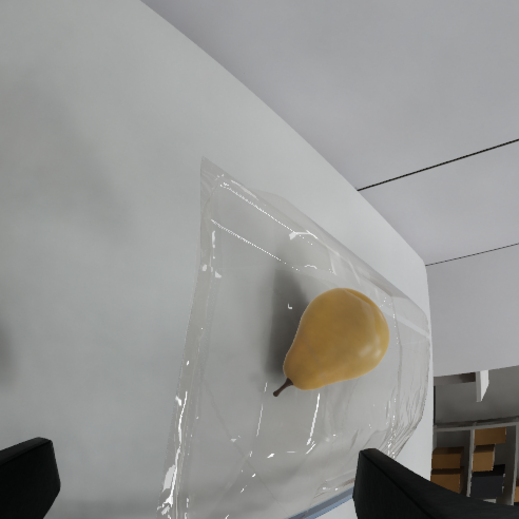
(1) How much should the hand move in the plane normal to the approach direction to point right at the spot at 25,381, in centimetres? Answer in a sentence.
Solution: Move the gripper 8.0 cm left and 1.4 cm up.
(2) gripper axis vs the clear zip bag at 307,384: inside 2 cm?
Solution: No.
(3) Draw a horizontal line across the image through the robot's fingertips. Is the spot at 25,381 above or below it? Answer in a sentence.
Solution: In the image, the spot at 25,381 is above the robot's fingertips.
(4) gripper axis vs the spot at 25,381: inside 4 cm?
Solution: No.
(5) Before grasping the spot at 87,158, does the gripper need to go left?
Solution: Yes.
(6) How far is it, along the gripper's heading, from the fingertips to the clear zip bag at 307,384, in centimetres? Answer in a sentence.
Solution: I'd say 5.5 cm.
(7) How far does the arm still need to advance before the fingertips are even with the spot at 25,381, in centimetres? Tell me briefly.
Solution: Approximately 3.3 cm.
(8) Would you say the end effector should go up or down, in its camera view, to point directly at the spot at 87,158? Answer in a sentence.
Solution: Go up.
